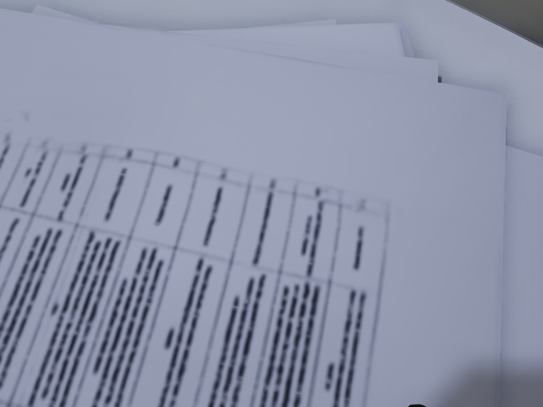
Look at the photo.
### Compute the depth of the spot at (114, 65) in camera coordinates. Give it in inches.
7.5 inches

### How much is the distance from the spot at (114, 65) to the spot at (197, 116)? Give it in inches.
1.5 inches

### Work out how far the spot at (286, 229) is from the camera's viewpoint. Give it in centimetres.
16.6 centimetres

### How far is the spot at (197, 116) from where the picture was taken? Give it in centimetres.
18.3 centimetres

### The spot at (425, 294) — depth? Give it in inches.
6.3 inches

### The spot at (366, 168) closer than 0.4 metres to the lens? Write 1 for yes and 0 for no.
1

